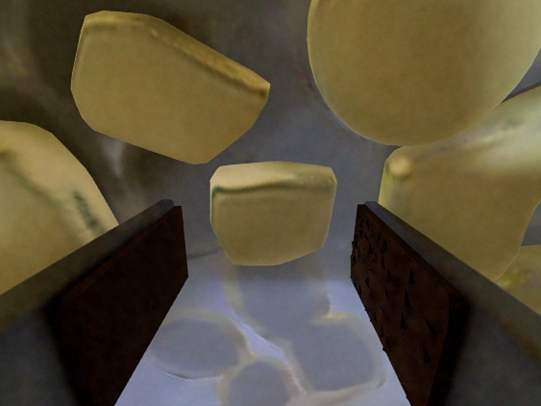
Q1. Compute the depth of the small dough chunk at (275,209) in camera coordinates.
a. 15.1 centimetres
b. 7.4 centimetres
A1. b. 7.4 centimetres

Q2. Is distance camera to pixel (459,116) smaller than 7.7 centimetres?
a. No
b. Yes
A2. b. Yes

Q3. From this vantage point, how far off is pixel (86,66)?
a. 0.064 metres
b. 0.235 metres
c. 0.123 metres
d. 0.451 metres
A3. a. 0.064 metres

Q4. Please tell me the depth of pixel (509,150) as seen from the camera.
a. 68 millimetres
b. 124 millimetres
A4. a. 68 millimetres

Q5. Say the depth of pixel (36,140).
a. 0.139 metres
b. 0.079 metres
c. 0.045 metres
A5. b. 0.079 metres

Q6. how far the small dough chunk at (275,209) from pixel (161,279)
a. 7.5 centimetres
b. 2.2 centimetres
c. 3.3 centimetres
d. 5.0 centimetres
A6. c. 3.3 centimetres

